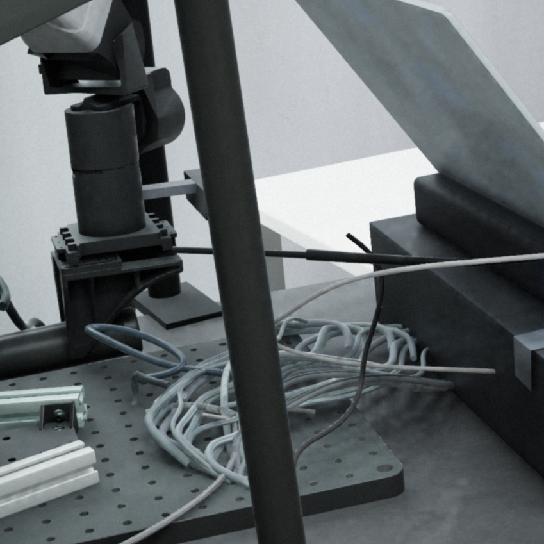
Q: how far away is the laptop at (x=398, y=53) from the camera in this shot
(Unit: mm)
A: 1058
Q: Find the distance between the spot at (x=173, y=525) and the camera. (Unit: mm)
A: 1006
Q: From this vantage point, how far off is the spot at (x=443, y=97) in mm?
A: 1053
